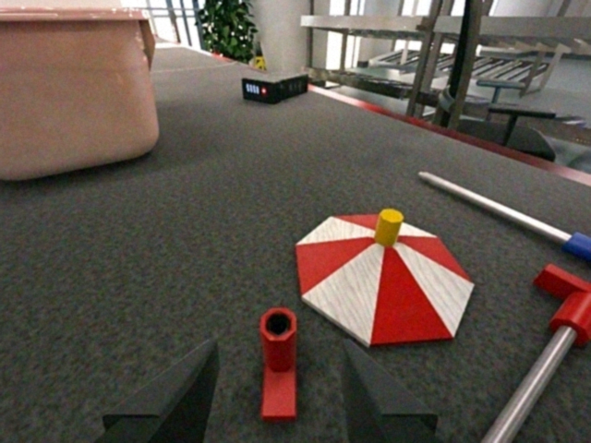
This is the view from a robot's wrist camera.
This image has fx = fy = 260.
The office chair near (453,107) is how far from the spot at (472,226)? [centimeters] Round it.
=> ~135 centimetres
So is the canopy near (388,259) further from the camera than 30 centimetres, would you say?
=> No
What distance is the spot at (335,246) from the camera at? [centimeters] Round it.
=> ~18 centimetres
Say the depth of the office chair near (453,107). [centimeters] Round it.
=> ~129 centimetres
Who is nearer to the camera, the pole near (579,241) or the red t-shaped bar near (277,405)?
=> The red t-shaped bar
